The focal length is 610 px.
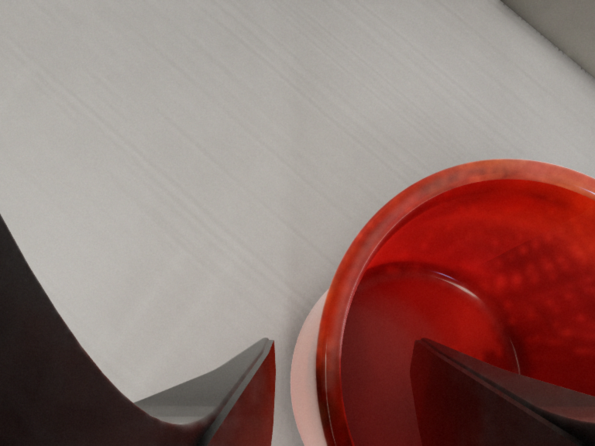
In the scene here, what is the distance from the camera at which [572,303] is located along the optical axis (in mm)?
167

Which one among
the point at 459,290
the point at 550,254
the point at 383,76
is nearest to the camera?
the point at 550,254

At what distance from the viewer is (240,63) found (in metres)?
0.219

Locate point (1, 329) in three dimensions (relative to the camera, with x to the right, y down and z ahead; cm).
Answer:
(-1.1, 0.4, 2.3)

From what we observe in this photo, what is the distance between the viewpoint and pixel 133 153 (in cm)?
20.4

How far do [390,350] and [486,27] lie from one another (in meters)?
0.135

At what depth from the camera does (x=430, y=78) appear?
0.230m

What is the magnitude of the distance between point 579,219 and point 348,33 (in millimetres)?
124

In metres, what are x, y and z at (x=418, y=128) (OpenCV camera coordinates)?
(0.045, -0.035, 0.223)

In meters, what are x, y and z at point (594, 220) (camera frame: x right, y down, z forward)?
(0.068, -0.001, 0.137)

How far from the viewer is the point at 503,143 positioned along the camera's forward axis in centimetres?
22.7

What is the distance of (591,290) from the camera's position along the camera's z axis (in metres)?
0.157

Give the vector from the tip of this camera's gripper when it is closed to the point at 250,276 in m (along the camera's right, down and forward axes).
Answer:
(-0.025, -0.011, 0.065)

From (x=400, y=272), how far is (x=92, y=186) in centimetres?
10.5

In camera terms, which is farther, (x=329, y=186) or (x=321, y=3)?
(x=321, y=3)

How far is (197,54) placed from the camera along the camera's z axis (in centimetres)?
21.8

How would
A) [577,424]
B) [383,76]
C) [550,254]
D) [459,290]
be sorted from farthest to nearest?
[383,76] → [459,290] → [550,254] → [577,424]

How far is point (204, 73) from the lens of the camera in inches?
8.51

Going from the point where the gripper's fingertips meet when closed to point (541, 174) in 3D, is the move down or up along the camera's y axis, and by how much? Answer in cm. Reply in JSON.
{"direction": "up", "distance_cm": 3.9}

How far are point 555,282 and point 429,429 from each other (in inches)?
2.91

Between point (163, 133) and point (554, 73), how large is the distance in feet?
0.504

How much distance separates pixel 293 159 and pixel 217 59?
4.6cm

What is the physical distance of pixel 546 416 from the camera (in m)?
0.066

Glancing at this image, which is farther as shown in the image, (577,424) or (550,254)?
(550,254)

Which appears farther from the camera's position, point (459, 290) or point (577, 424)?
point (459, 290)

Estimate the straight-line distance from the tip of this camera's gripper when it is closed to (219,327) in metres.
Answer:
0.069

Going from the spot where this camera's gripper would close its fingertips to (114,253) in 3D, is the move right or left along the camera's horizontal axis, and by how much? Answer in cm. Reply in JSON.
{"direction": "left", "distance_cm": 6.8}
